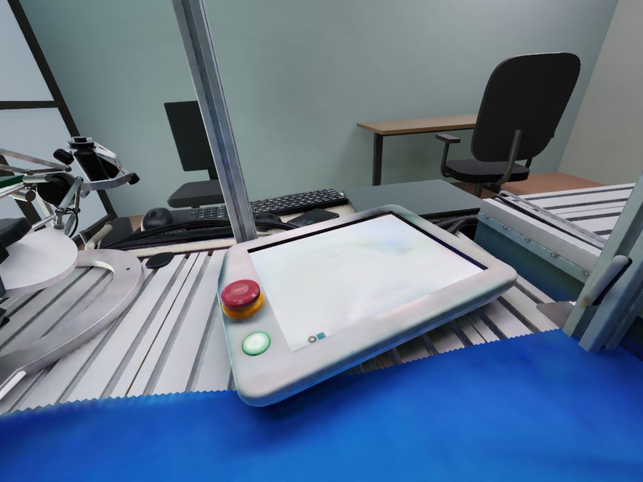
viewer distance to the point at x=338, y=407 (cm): 23.0
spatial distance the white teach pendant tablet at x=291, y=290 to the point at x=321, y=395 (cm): 11.3
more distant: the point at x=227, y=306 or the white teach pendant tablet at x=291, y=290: white teach pendant tablet at x=291, y=290
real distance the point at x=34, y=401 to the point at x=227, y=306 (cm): 19.7
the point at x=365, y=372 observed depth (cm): 25.9
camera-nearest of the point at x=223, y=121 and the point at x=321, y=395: point at x=321, y=395
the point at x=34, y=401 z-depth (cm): 25.2
